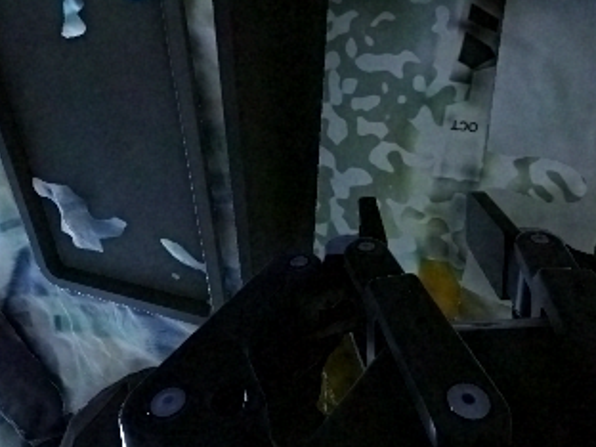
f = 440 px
What depth would a depth sensor at the camera report for the dark grey lid seen at (125, 107)?
a: 21.0 cm b: 11.3 cm c: 6.1 cm d: 39.1 cm
Answer:
d
Is pixel (537, 127) further back in the scene than pixel (243, 340)?
a: Yes b: No
Answer:
a
Which one is more in the foreground, pixel (193, 365) or pixel (220, 218)?
a: pixel (220, 218) b: pixel (193, 365)
Answer:
b
